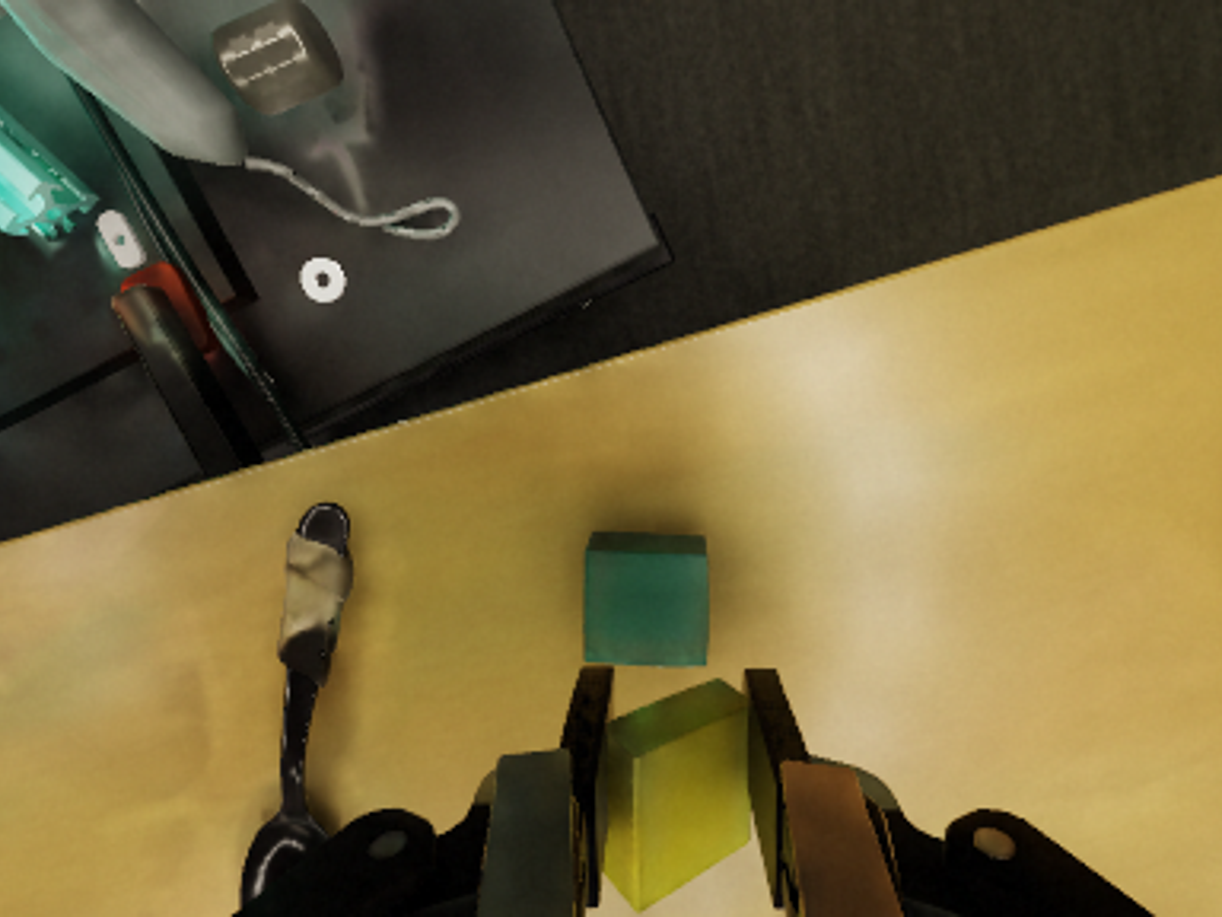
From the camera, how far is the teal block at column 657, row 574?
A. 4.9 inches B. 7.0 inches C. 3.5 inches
B.
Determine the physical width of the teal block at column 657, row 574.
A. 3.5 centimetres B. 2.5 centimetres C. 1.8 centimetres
A.
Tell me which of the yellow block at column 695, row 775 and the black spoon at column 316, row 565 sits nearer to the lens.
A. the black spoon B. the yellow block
B.
